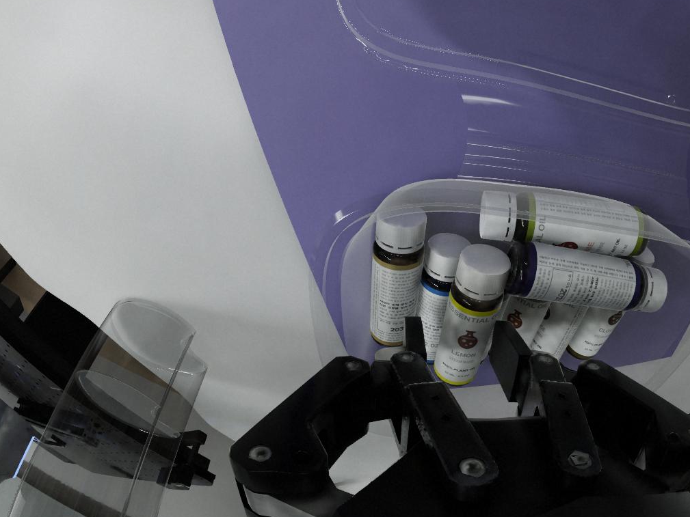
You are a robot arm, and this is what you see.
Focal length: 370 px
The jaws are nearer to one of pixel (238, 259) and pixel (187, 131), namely pixel (238, 259).
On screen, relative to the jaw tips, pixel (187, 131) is higher.
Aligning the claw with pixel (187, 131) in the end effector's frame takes 128 millimeters to the left and 102 millimeters up.
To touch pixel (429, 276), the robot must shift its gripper 12 millimeters to the left, 28 millimeters up and 10 millimeters forward.
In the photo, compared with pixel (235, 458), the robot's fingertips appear higher.
